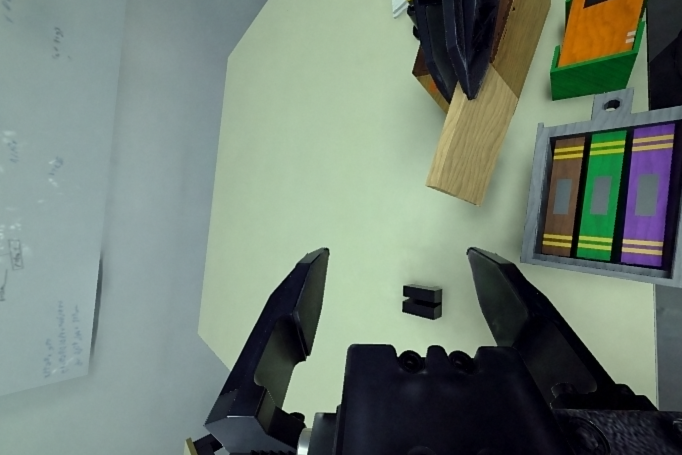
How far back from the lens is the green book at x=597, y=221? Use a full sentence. From the lens, the green book at x=597, y=221 is about 149 mm away.
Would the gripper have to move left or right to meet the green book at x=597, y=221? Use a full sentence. To line up with the green book at x=597, y=221, the gripper must shift right.
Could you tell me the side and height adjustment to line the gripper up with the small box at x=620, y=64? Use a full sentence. The in-plane displacement between the gripper axis and the small box at x=620, y=64 amounts to 170 mm to the right and 91 mm up.
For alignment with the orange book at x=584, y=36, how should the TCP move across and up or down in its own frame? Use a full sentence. Getting the TCP in line with the orange book at x=584, y=36 takes 151 mm to the right and 111 mm up.
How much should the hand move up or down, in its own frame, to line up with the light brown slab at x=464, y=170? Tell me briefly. Go 29 mm up.
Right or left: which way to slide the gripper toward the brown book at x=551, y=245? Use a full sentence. To bring the tool in line with the brown book at x=551, y=245, nudge it right.
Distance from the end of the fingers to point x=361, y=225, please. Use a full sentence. Measured at the fingertips, my distance to point x=361, y=225 is 261 mm.
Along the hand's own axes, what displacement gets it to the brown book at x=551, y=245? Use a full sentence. It's 113 mm to the right, 21 mm down and 34 mm forward in the gripper's frame.
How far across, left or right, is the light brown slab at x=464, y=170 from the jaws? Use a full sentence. The arm's lateral step to align the jaws with the light brown slab at x=464, y=170 is 44 mm to the right.
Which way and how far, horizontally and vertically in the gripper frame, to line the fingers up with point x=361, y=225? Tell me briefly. You'd move 38 mm to the left and 118 mm down.
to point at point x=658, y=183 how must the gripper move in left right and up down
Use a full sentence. The planar move that aligns the end effector with point x=658, y=183 is 153 mm to the right and 27 mm up.
